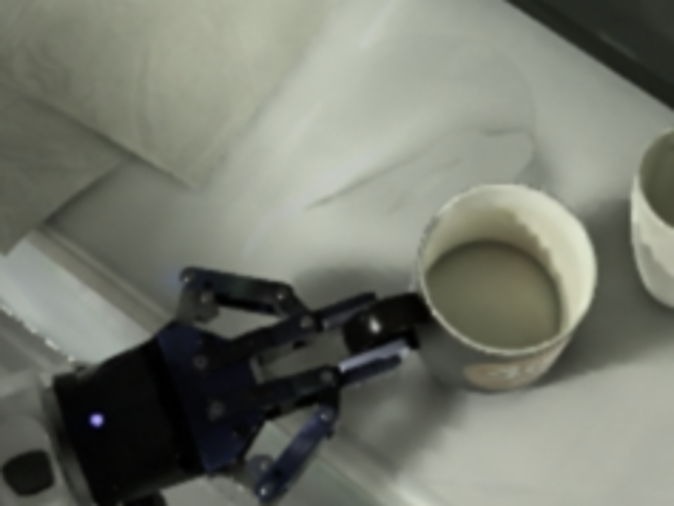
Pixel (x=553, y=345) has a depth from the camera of 3.5 feet.
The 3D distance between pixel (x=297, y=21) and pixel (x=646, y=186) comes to 0.8 feet.
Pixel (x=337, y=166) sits 4.0 feet from the camera.
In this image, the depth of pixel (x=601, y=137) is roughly 4.0 feet.
